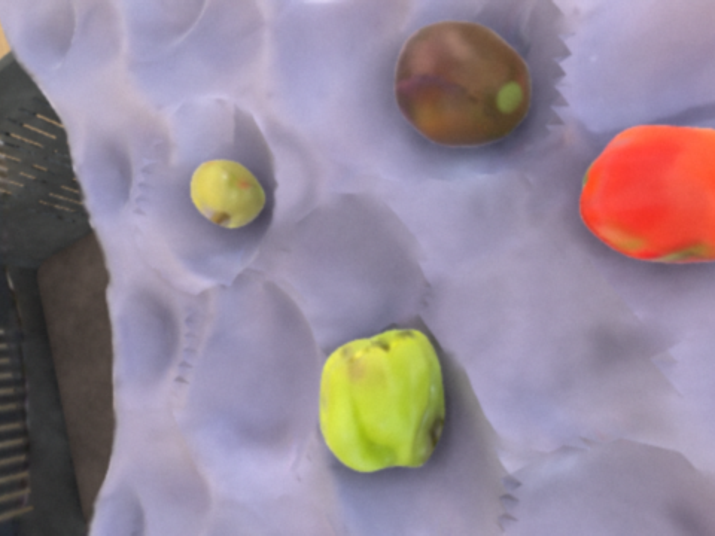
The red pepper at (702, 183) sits 13.3 cm from the camera.
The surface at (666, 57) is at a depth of 16.6 cm.
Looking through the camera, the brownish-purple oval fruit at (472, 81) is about 16.4 cm away.
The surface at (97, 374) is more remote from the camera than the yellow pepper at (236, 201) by 32.1 cm.
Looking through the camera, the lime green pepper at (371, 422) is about 17.5 cm away.
